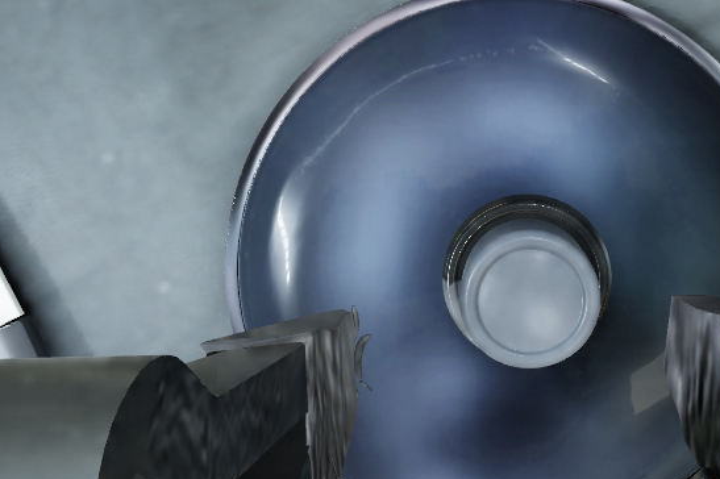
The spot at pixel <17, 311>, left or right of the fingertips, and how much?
Something like 0.103 meters left.
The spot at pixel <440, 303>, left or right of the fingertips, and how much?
Something like 0.014 meters left.
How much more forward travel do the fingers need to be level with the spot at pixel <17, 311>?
The spot at pixel <17, 311> is 0.039 meters ahead.
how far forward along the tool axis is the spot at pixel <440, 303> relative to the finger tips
0.033 meters in the pointing direction.
